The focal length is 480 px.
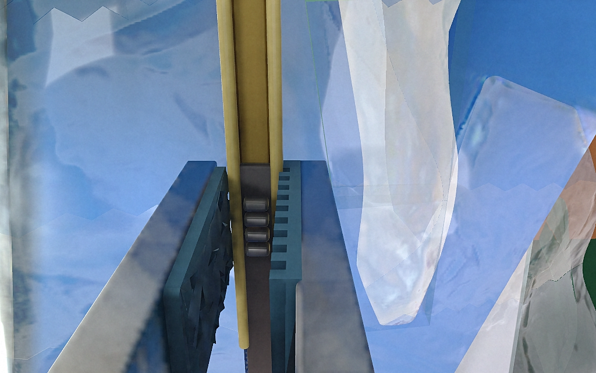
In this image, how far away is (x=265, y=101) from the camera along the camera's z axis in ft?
0.284

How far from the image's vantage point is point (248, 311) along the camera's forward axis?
105 millimetres

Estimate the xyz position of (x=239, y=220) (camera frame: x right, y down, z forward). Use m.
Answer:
(-0.012, 0.007, 0.095)

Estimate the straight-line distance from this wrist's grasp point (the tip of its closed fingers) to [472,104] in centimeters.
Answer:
8.8

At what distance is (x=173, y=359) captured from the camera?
2.40 inches

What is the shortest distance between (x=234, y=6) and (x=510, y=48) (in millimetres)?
99

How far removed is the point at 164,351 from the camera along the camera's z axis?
5.8 centimetres

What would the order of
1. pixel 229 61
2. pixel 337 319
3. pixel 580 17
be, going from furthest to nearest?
1. pixel 580 17
2. pixel 229 61
3. pixel 337 319

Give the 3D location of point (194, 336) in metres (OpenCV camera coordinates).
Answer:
(-0.014, 0.020, 0.064)

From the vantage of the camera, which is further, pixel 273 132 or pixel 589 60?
pixel 589 60

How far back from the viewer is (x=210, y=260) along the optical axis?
3.03 inches

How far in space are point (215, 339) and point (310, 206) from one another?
2.7 centimetres

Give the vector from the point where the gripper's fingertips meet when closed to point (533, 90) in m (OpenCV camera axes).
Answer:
(0.082, -0.036, 0.050)

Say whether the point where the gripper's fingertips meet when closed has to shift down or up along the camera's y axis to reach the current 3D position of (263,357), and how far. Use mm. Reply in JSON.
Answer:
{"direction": "down", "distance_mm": 34}

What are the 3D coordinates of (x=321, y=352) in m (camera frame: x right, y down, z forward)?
(0.002, 0.016, 0.047)

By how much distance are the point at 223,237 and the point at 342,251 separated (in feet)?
0.107

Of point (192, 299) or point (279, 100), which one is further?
point (279, 100)

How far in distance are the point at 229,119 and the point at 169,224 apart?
0.024 meters

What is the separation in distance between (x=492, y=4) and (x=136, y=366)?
0.448ft

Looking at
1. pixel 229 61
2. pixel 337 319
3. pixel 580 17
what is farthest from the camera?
pixel 580 17

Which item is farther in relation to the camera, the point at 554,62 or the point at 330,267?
the point at 554,62

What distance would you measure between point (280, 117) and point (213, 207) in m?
0.021

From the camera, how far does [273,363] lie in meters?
0.064

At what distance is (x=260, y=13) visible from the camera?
0.080 meters

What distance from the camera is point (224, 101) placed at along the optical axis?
0.085 m

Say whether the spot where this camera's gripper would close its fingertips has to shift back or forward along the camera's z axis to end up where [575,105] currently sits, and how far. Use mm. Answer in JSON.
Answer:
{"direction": "forward", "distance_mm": 52}

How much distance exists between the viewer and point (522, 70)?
14.7cm
